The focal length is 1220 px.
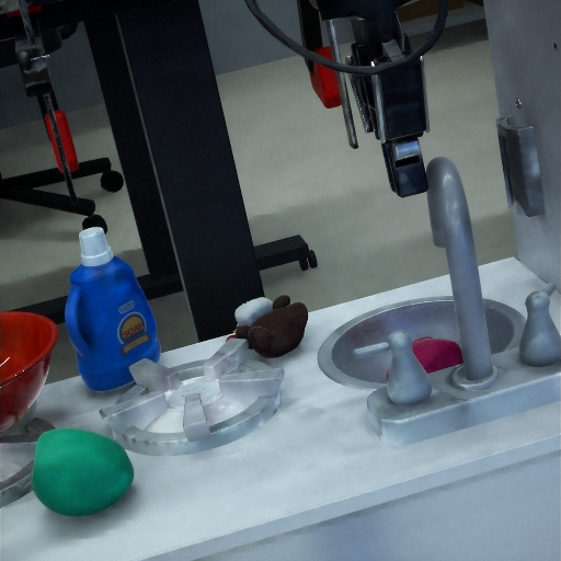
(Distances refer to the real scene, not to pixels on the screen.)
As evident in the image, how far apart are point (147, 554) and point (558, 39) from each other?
0.453 metres

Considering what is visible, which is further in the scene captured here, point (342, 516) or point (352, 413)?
point (352, 413)

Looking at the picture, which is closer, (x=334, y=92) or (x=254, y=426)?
(x=254, y=426)

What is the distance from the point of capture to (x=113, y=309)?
962 millimetres

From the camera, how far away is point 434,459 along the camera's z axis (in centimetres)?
78.9

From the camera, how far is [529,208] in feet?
3.192

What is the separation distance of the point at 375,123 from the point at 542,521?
0.959 ft

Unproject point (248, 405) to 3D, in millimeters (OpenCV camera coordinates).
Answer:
(-24, 92, 899)

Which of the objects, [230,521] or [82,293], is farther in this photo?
[82,293]

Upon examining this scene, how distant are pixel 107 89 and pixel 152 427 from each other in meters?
1.359

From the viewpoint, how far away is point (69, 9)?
114.7 cm

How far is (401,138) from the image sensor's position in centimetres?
81.1

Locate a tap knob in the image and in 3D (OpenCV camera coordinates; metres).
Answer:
(402, 370), at (0.082, 0.060, 0.818)

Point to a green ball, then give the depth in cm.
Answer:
[69, 456], 78.5 cm

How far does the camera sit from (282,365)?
0.965 meters

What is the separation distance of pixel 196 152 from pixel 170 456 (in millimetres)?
431

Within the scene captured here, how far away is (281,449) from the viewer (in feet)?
2.758

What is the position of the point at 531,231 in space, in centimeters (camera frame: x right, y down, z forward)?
(20.9, -4.1, 101.6)

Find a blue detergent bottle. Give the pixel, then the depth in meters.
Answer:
[116, 323], 0.965 meters

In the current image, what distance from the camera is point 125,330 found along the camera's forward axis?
97.0 cm

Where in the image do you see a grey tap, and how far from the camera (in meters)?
[478,358], 0.826 meters
